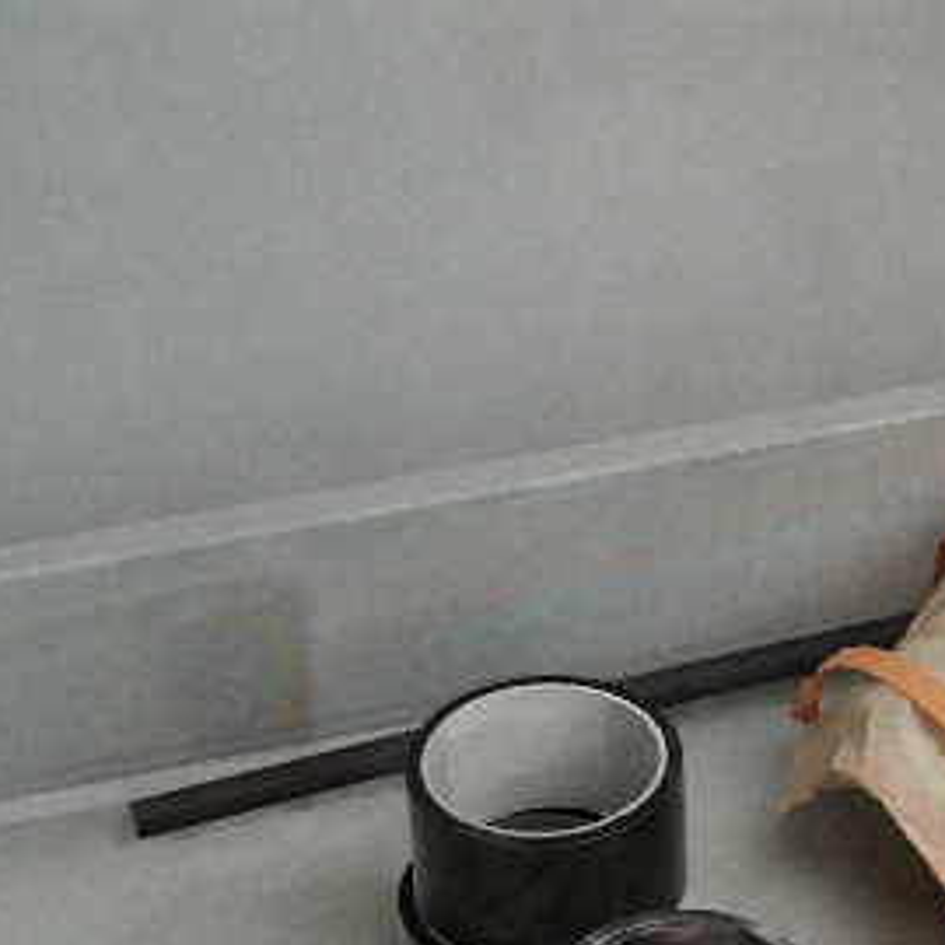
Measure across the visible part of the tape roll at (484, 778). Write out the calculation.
Physical size: about 8.9 cm
Edges: (410, 826), (685, 814)
Size in pixels = sqrt((685 - 410)^2 + (826 - 814)^2) = 275 px
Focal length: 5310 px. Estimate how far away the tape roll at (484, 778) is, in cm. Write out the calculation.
Depth = focal length * physical size / size in pixels = 5310 * 8.9 / 275 = 171.9 cm
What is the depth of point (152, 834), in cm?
185.2
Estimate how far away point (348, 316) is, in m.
1.811
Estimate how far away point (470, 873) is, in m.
1.712
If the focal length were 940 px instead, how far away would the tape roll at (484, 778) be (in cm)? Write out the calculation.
Depth = focal length * physical size / size in pixels = 940 * 8.9 / 275 = 30.4 cm
